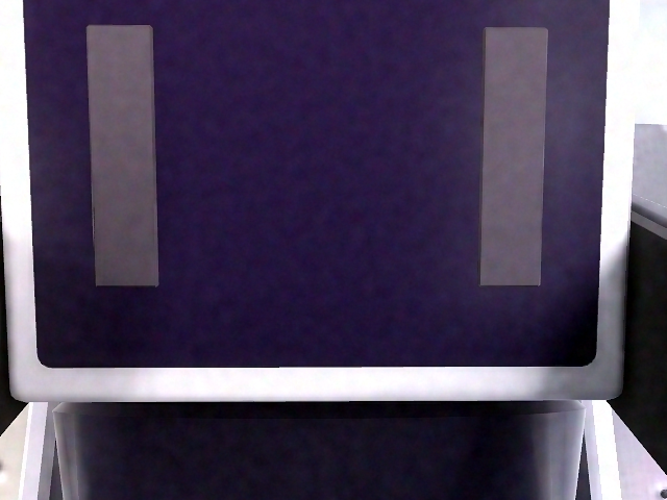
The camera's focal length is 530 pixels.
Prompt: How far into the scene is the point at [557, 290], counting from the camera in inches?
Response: 2.9 inches

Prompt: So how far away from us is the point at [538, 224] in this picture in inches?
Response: 2.8 inches

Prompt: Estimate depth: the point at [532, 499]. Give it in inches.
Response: 3.5 inches

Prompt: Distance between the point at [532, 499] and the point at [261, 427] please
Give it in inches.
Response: 1.8 inches

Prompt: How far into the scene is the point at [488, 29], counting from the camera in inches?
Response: 2.8 inches

